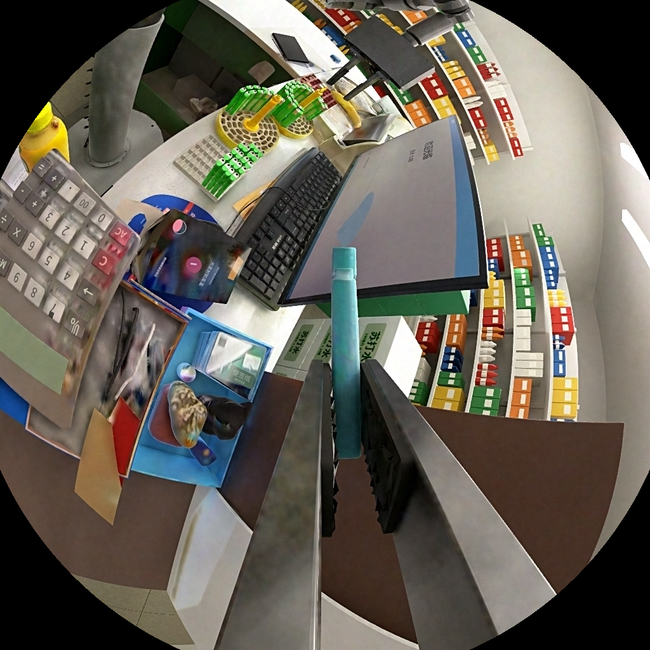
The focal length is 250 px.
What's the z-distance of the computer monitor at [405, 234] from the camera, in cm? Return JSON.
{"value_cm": 25.9}
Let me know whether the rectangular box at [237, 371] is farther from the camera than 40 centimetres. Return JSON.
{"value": false}
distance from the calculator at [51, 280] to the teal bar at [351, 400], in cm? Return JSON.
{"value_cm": 22.7}
